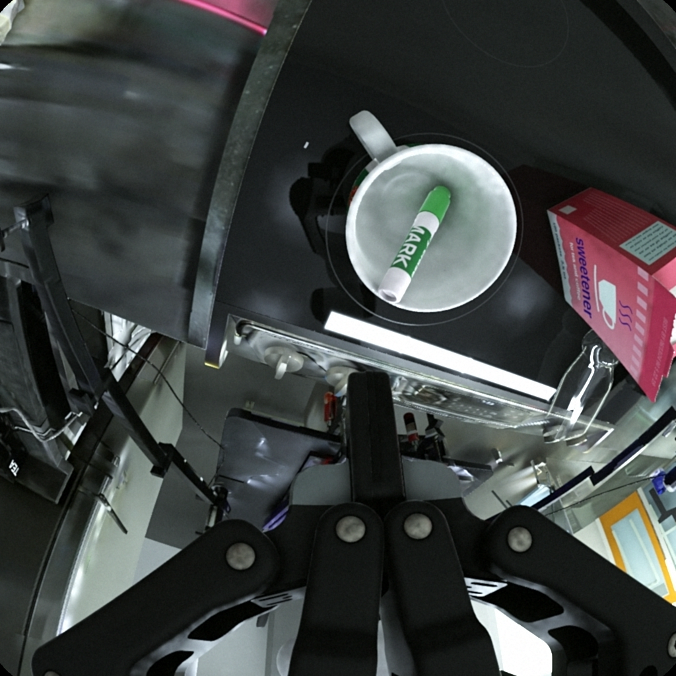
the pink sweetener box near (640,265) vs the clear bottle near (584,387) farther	the clear bottle
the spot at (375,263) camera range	26 cm
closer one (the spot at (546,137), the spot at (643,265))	the spot at (643,265)
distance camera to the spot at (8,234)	17 cm
